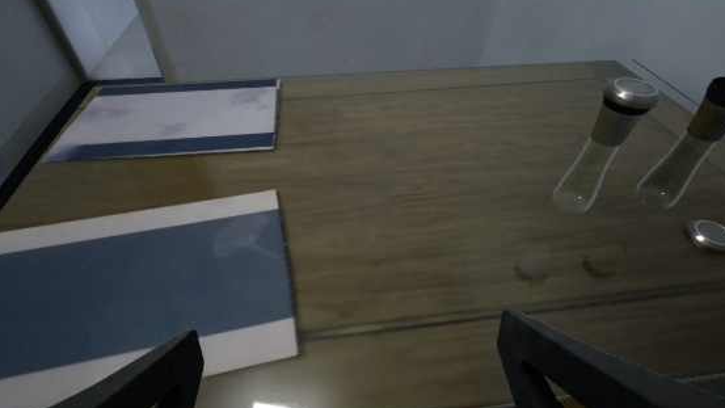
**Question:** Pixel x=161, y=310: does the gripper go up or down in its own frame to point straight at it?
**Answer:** down

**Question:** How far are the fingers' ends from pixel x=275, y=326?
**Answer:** 37.3 cm

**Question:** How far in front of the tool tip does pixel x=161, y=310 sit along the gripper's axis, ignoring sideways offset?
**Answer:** 30.5 cm

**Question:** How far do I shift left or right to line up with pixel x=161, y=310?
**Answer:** left by 23.5 cm

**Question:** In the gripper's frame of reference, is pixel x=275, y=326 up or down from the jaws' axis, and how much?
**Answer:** down by 23.2 cm

